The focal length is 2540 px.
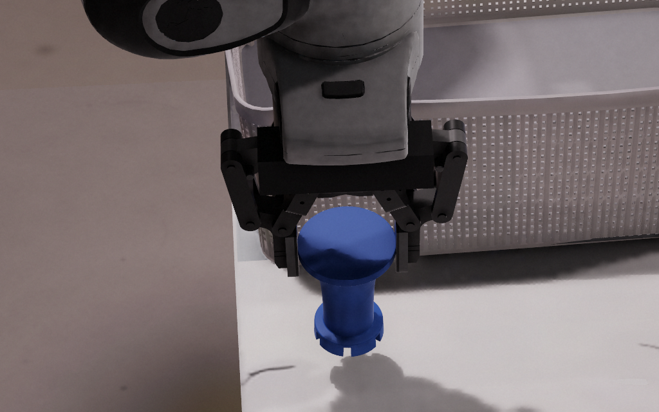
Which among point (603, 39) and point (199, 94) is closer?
point (603, 39)

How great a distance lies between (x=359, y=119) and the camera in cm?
127.7

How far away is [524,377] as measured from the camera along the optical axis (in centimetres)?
152.3

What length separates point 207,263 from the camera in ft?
9.251

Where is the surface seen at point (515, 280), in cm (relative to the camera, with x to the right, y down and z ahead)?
(11.7, 4.7, 159.5)

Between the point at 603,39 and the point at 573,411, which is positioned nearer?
the point at 573,411

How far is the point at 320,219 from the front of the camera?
4.829 feet

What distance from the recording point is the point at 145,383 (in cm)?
266.5

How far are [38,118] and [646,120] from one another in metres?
1.590

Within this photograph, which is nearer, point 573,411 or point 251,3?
point 251,3

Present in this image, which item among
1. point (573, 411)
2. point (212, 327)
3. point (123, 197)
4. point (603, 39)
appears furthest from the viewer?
point (123, 197)

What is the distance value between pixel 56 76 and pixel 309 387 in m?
1.651

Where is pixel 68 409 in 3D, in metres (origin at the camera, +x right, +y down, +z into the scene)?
(-0.271, 0.211, 2.638)

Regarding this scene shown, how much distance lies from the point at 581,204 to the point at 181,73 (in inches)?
61.45

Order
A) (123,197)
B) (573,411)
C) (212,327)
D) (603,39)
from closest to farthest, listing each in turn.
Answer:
1. (573,411)
2. (603,39)
3. (212,327)
4. (123,197)

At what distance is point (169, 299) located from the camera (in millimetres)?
2774

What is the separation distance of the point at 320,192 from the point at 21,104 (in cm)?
180.3

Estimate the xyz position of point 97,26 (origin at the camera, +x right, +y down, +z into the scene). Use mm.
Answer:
(-113, -88, 1240)

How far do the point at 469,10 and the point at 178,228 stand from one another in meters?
1.104

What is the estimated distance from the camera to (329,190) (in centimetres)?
131.1

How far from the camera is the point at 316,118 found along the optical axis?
1277 mm

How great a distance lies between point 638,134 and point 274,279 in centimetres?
24.6

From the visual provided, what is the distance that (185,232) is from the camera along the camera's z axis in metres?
2.865
